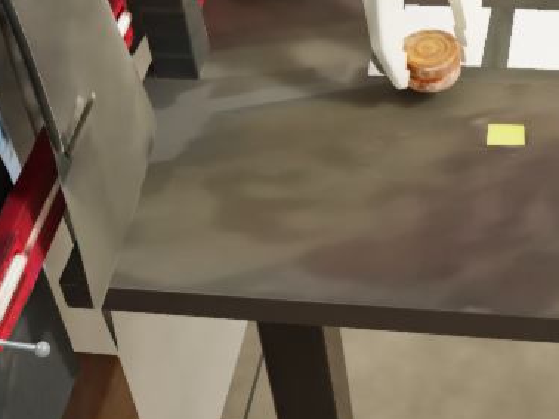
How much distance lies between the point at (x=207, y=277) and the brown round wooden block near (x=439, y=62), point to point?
16.3 cm
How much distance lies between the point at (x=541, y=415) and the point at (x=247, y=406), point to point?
31.9 cm
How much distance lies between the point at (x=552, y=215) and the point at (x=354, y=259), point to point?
9.8 cm
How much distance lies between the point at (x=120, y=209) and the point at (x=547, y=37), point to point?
25.4 cm
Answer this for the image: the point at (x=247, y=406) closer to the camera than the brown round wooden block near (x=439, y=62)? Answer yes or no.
no
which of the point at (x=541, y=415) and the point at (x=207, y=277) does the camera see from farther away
the point at (x=541, y=415)
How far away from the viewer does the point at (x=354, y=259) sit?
64.9 cm
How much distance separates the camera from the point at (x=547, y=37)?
74.3 cm
